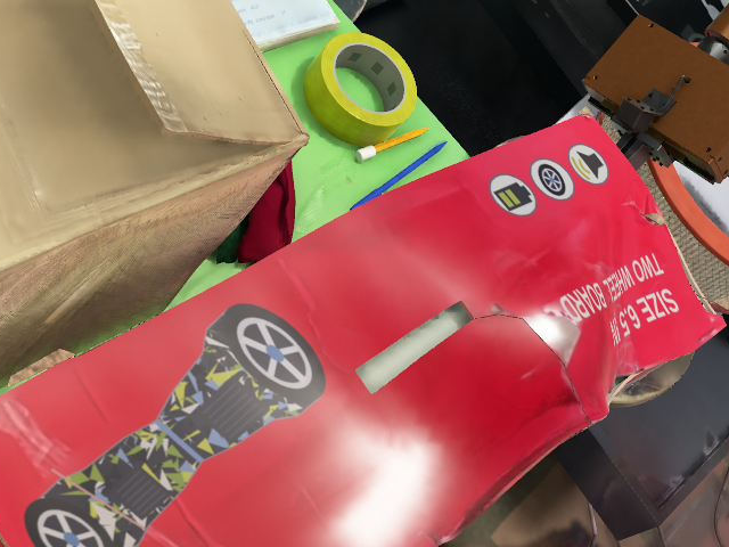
| larger camera distance the surface at [272, 311] or the yellow tape roll at [343, 51] | the yellow tape roll at [343, 51] |
| range to the surface at [525, 207] | 92.0 cm |
| sensor-to-blue pen at [416, 163] distance | 122.1 cm |
| camera depth of the surface at [632, 84] | 108.7 cm |
| camera range to the surface at [158, 113] | 62.4 cm |
| farther object (the surface at [442, 320] | the pencil at [370, 149]) | the pencil at [370, 149] |
| the surface at [275, 507] distance to camera | 73.5 cm |
